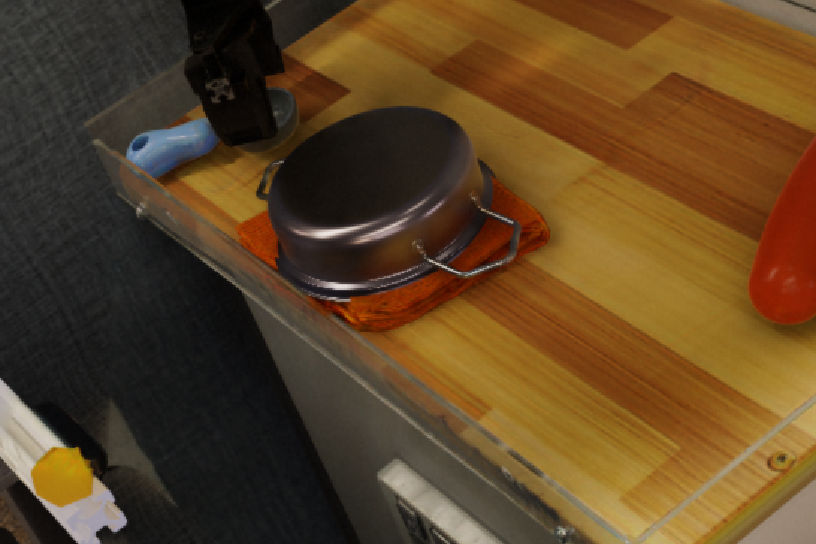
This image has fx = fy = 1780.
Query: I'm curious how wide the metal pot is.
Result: 95 mm
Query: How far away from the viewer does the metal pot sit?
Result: 697 mm
